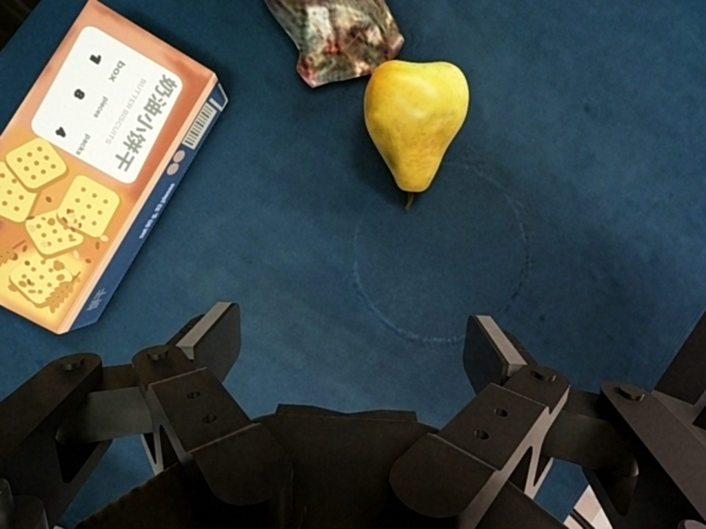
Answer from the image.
[INFO] closer to viewer the surface at (x=487, y=227) vs the yellow fruit at (x=418, y=94): the yellow fruit at (x=418, y=94)
[INFO] the surface at (x=650, y=340) z-depth: 361 millimeters
[INFO] the surface at (x=368, y=116) depth estimate: 275 millimeters
[INFO] est. distance the yellow fruit at (x=418, y=94) to the surface at (x=331, y=431): 230 millimeters
